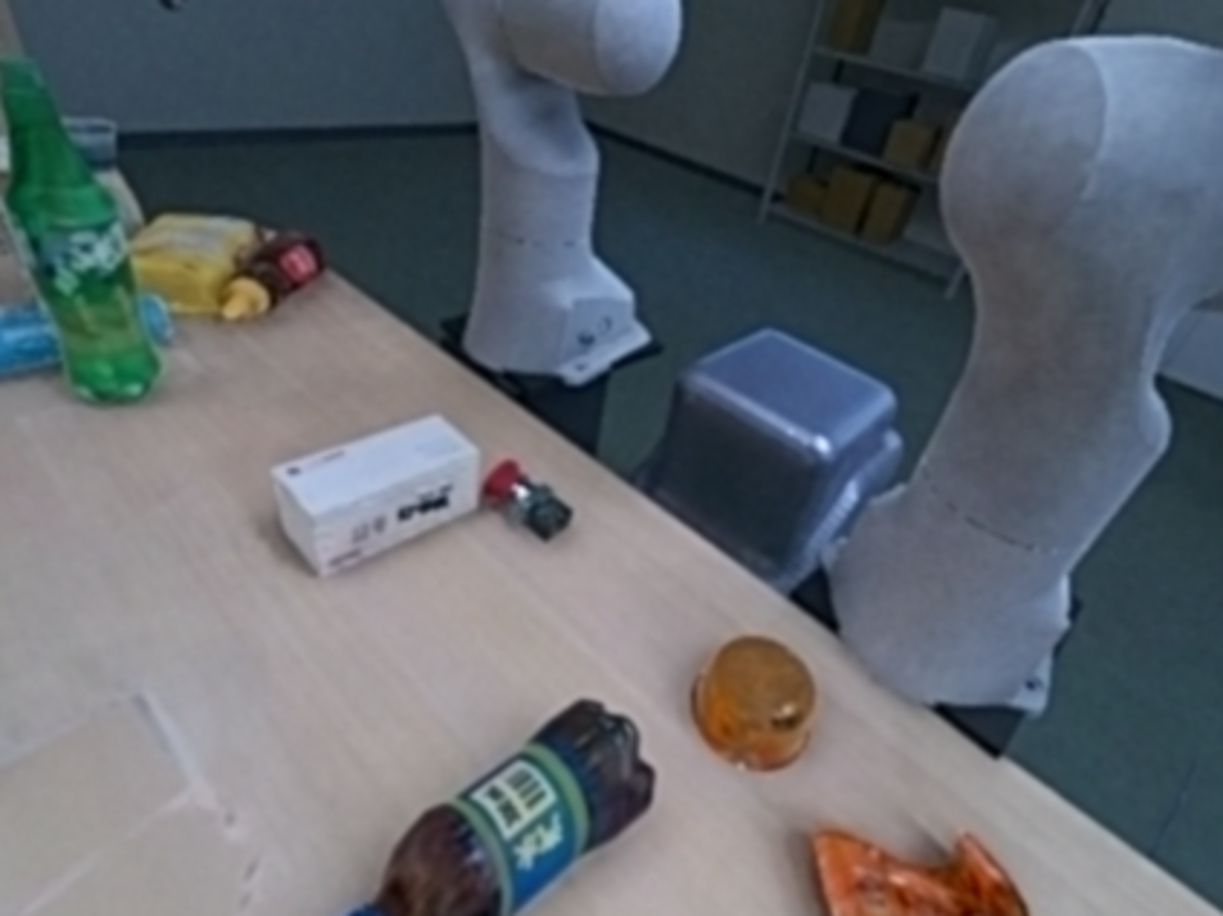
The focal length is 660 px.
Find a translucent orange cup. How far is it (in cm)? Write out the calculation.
Location: (730, 712)
Endpoints: (691, 703), (814, 703)
Size in pixels = 814 - 691 = 123 px
Real size ≈ 7.7 cm
Distance from the camera = focal length * real size / size in pixels = 660 * 7.7 / 123 = 41.3 cm
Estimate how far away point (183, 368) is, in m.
0.616
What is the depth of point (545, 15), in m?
0.505
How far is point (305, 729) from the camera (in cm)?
37.0
